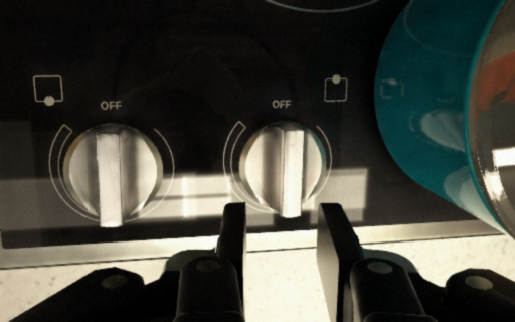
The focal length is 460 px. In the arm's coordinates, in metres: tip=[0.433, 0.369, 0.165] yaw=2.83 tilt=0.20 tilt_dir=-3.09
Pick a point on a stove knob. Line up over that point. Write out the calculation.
Stove knob: at (295, 160)
Where the gripper would land: (246, 179)
Offset right in the picture ~ 0.018 m
Offset up in the picture ~ 0.011 m
Picture right, in the arm's axes = (cos(yaw), sin(yaw)) = (cos(2.83), sin(2.83)) = (-0.952, 0.307)
Picture up, in the arm's axes = (-sin(yaw), cos(yaw)) = (-0.307, -0.952)
Move = offset right * picture right + offset up * picture up = 0.018 * (-0.952, 0.307) + 0.011 * (-0.307, -0.952) = (-0.021, -0.005) m
Target = tip + move = (0.433, 0.369) + (-0.021, -0.005) = (0.412, 0.364) m
Distance to move = sqrt((-0.021)**2 + (-0.005)**2) = 0.022 m
Lined up already (within 0.02 m)? 0.022 >= 0.02, so no
